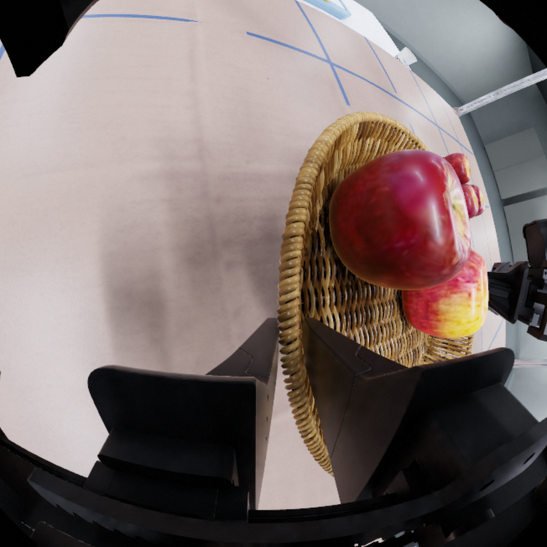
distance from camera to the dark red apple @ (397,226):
101 mm
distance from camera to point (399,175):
98 mm
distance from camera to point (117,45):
172 mm
